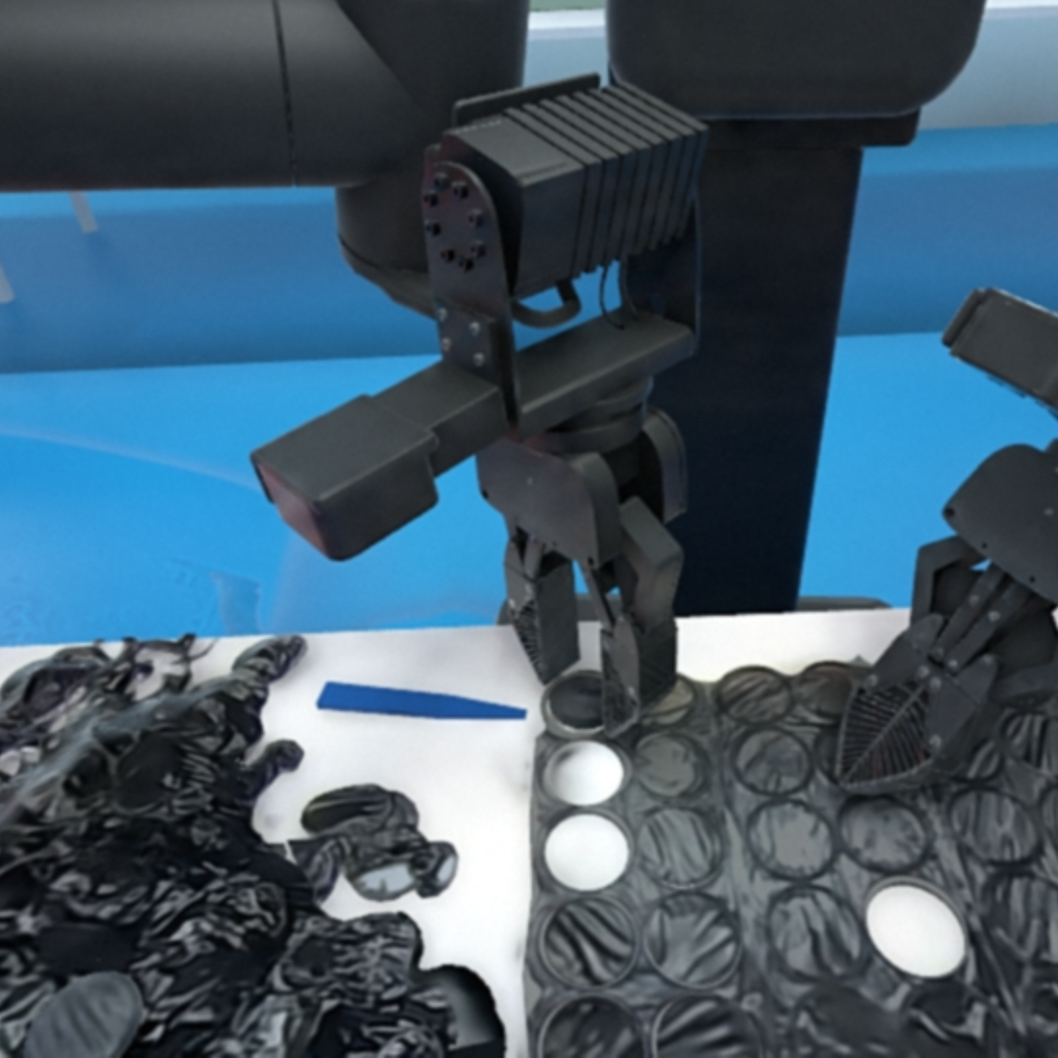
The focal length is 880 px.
Tell me the width of the dark grey disc located at (675,766) in the real world. Measure in cm. Leave out the unit.
3.7

Give me the range from the camera to the dark grey disc located at (675,766). Measure in cm. Leave out the unit.
42.4

Measure how far the dark grey disc located at (675,766) and the dark grey sheet located at (1008,829) are from each other. Measure in cm. Leave out the unit.
15.0

What's the distance from my viewpoint to the dark grey sheet located at (1008,829), in cm? Leave out the unit.
39.2

